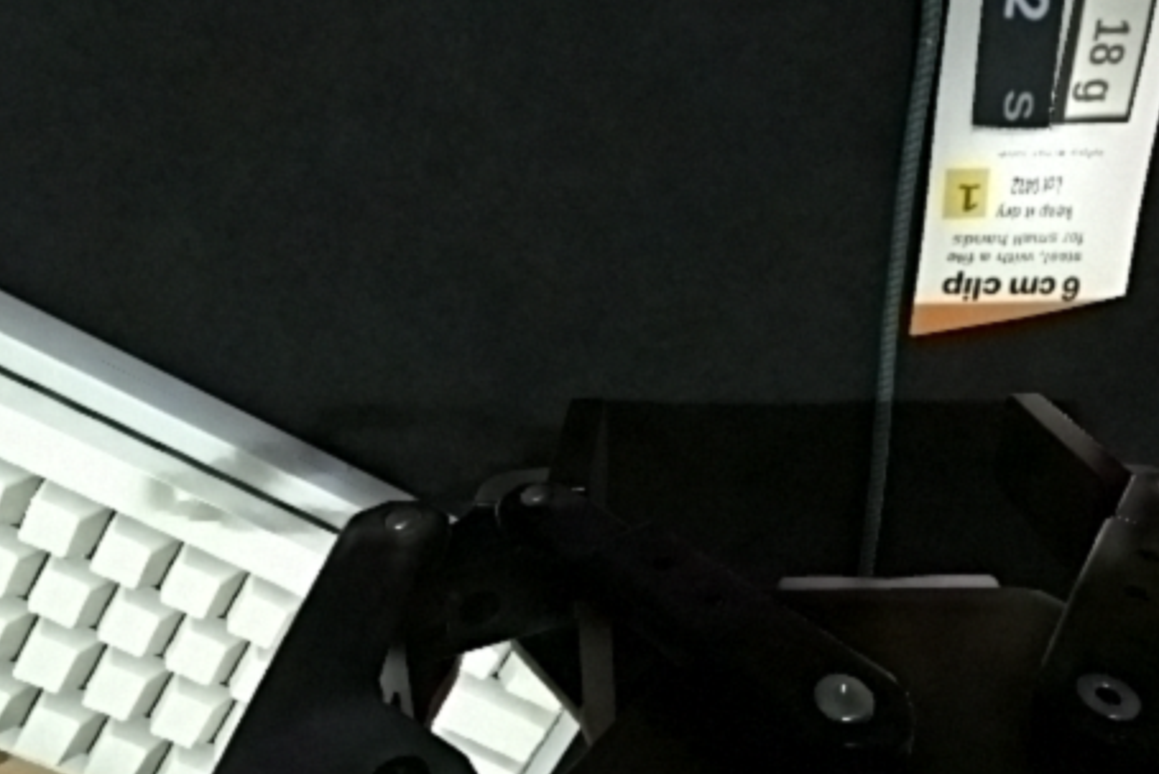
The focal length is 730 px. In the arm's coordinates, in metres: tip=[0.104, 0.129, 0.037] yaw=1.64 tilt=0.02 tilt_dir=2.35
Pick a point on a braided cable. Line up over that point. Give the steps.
Braided cable: pixel (912, 149)
Where the gripper would land: (766, 345)
Error right in the image ≈ 0.035 m
Error up in the image ≈ 0.057 m
Image right, in the arm's axes = (cos(yaw), sin(yaw)) = (cos(1.64), sin(1.64)) = (-0.069, 0.998)
Image up, in the arm's axes = (-sin(yaw), cos(yaw)) = (-0.998, -0.069)
Move = error right × image right + error up × image up = 0.035 × (-0.069, 0.998) + 0.057 × (-0.998, -0.069) = (-0.059, 0.031) m
Target = tip + move = (0.104, 0.129) + (-0.059, 0.031) = (0.045, 0.160) m
Length of the move = √((-0.059)² + 0.031²) = 0.067 m
Lined up before moving (within 0.02 m)? 0.067 ≥ 0.02, so no
